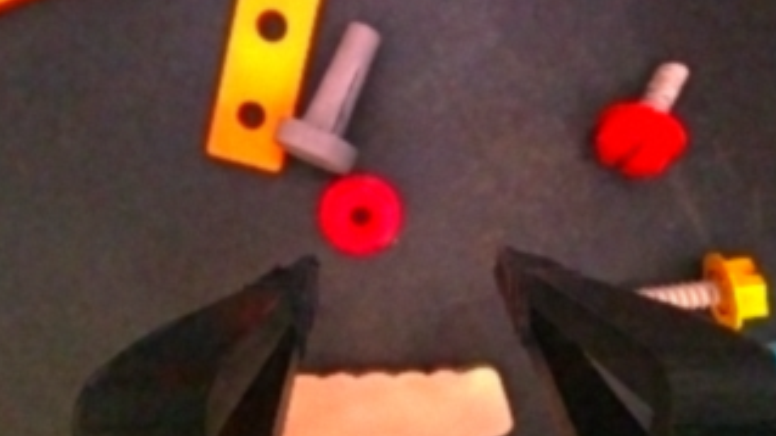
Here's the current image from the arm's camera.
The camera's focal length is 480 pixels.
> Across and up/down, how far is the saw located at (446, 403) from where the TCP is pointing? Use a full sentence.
In its own frame, the gripper should go toward the saw located at (446, 403) by 2.0 centimetres to the right and 9.8 centimetres down.
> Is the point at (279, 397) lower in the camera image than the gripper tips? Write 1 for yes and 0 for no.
1.
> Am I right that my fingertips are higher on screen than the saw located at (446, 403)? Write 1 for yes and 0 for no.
1.
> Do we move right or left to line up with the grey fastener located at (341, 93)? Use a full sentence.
Relative to the end effector, the grey fastener located at (341, 93) falls on the left.
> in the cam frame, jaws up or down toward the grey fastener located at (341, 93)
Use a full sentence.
To point right at the grey fastener located at (341, 93), the image-frame shift for the gripper is up.
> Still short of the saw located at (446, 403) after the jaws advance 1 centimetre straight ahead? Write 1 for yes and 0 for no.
1
